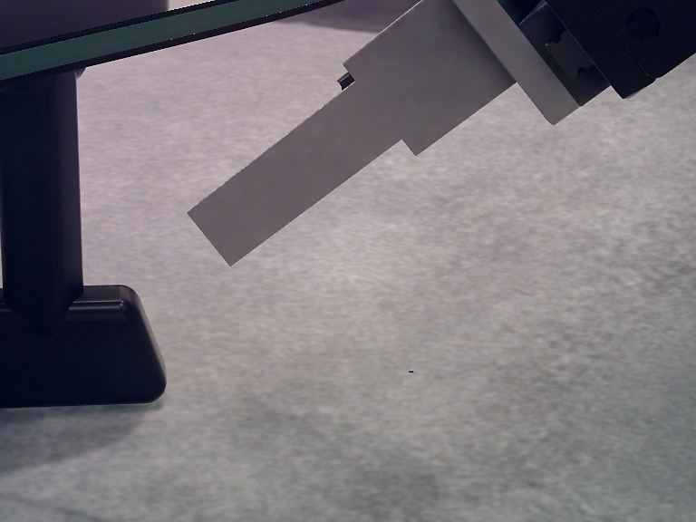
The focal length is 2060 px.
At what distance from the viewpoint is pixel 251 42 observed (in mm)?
2062

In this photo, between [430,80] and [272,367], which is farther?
[272,367]

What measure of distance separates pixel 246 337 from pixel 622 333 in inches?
10.32

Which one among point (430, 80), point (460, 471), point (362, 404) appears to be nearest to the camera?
point (430, 80)

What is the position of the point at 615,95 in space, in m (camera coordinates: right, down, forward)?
(0.250, -0.155, 1.926)

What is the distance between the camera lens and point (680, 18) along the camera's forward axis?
0.32 meters

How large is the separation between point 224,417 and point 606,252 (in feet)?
1.30

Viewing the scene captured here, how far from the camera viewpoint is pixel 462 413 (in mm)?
1322

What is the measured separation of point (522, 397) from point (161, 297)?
0.29 m

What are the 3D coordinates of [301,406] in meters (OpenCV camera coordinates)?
(-0.030, 0.094, 1.328)

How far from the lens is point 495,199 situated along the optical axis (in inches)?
65.85

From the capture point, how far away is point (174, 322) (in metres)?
1.44

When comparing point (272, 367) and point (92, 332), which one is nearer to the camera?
point (92, 332)

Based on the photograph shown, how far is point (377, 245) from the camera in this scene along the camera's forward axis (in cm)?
158.0

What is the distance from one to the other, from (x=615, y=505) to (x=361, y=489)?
0.15 metres

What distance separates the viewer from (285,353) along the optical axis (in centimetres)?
139.9

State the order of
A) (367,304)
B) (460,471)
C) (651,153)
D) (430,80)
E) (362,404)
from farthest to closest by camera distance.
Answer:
1. (651,153)
2. (367,304)
3. (362,404)
4. (460,471)
5. (430,80)

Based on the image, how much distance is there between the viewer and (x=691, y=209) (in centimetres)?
166.0

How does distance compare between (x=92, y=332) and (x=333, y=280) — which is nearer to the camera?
(x=92, y=332)

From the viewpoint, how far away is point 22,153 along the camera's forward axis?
123.9 cm

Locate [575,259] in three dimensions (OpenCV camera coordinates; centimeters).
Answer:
(17.3, -0.1, 156.0)

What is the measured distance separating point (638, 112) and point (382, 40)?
1541 millimetres

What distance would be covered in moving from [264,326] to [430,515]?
279 mm
